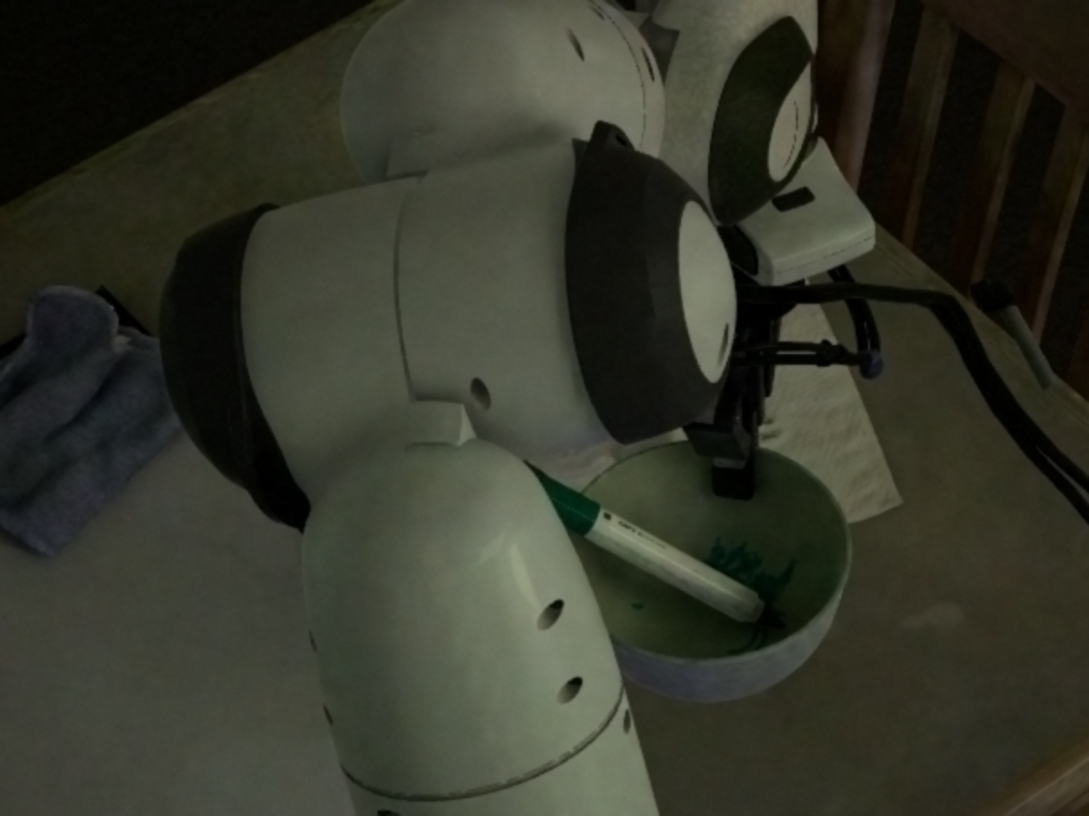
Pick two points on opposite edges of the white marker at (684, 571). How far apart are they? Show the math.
Real size ~ 11.9 cm
Endpoints: (595, 523), (785, 626)
Size in the image = sqrt((785 - 595)**2 + (626 - 523)**2) = 216 px
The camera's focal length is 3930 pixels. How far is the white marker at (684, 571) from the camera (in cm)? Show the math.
Distance from the camera = focal length * real size / size in the image = 3930 * 11.9 / 216 = 216.5 cm
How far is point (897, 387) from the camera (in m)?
2.315
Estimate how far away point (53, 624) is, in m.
2.229
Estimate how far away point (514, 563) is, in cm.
139.8
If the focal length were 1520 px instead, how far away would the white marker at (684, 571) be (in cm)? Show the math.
Distance from the camera = focal length * real size / size in the image = 1520 * 11.9 / 216 = 83.7 cm
